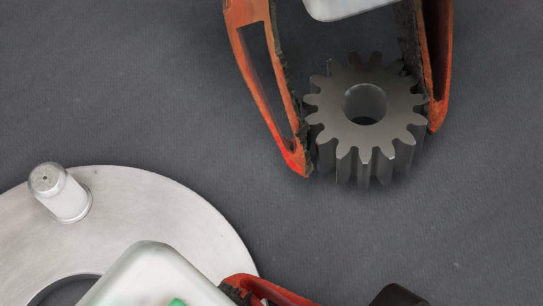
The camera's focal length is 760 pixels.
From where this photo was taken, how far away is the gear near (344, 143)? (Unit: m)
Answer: roughly 0.247 meters
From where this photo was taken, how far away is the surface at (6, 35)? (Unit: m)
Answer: roughly 0.335 meters
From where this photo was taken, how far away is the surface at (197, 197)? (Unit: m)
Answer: roughly 0.286 meters
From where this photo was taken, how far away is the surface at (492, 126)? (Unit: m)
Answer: roughly 0.294 meters
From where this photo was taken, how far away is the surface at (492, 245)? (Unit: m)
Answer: roughly 0.276 meters
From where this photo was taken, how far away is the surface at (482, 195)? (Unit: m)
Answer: roughly 0.284 meters
